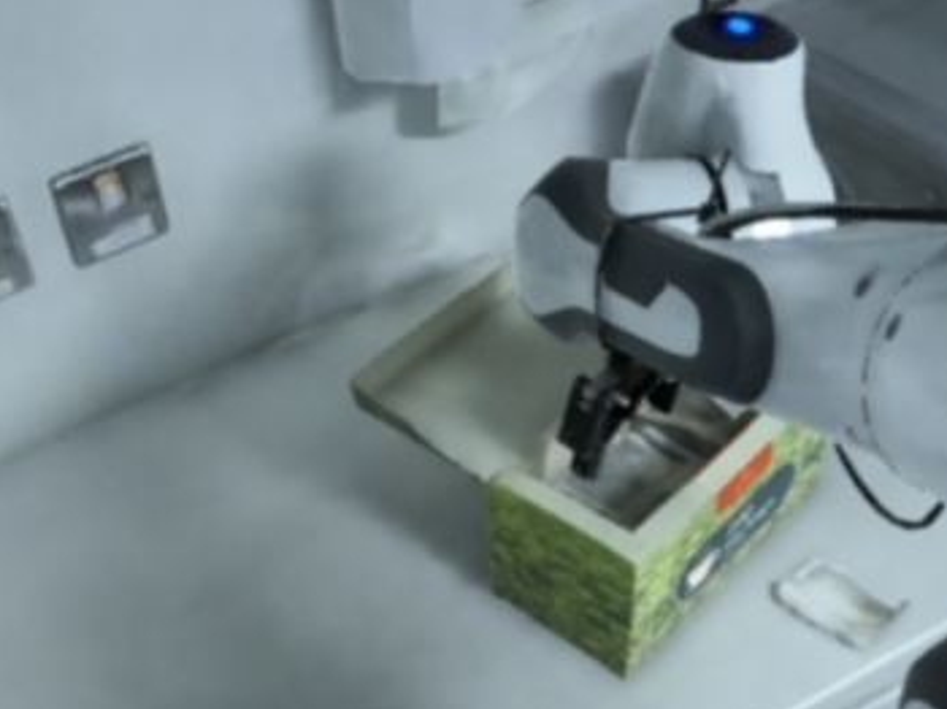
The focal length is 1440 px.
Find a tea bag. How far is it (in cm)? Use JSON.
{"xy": [840, 596], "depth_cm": 106.8}
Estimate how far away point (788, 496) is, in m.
1.104
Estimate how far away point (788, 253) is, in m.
0.591
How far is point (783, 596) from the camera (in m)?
1.067
